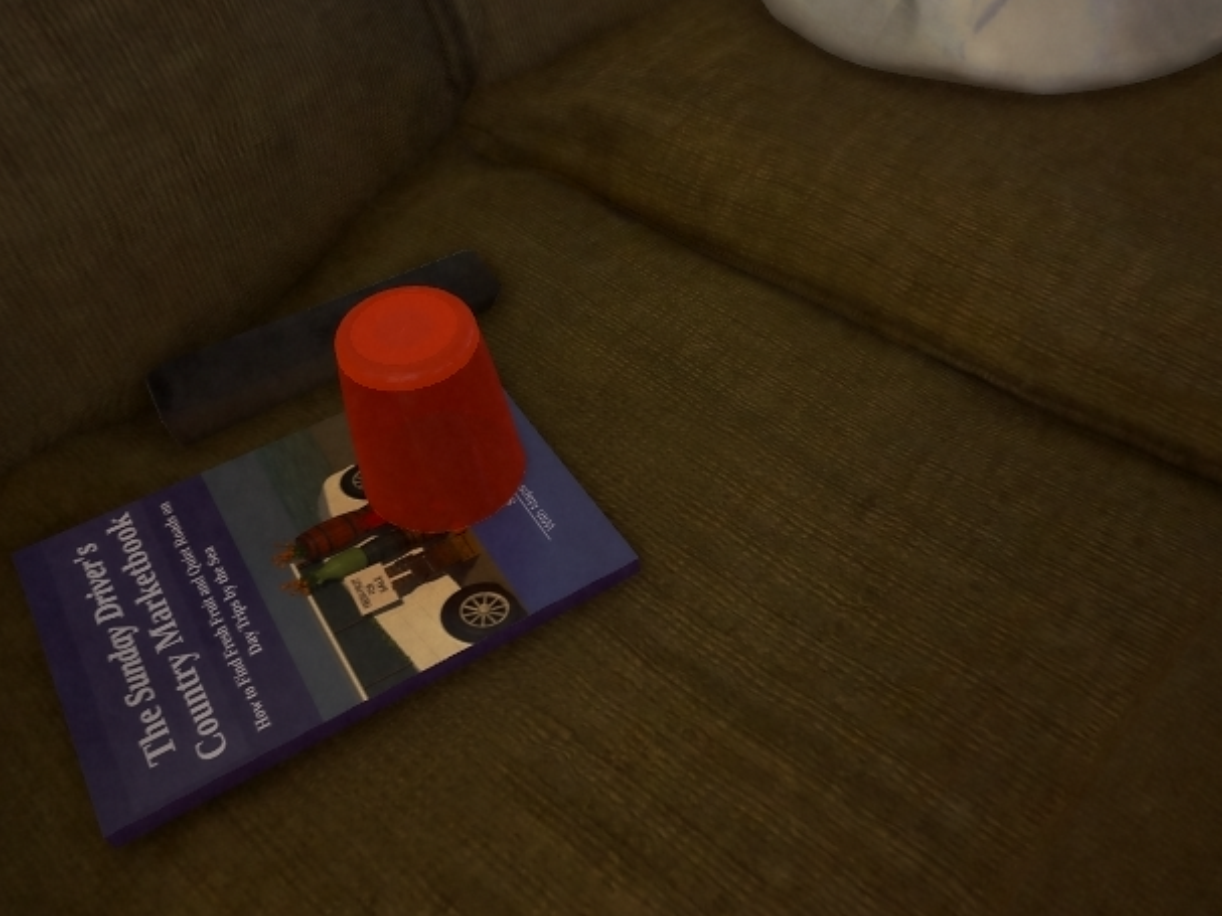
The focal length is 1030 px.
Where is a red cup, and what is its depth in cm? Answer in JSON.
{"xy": [470, 462], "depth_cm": 43.1}
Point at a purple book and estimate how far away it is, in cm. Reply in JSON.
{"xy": [232, 594], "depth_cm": 43.5}
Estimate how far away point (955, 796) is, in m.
0.370
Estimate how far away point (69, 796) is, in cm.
39.9
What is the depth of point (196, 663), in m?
0.414
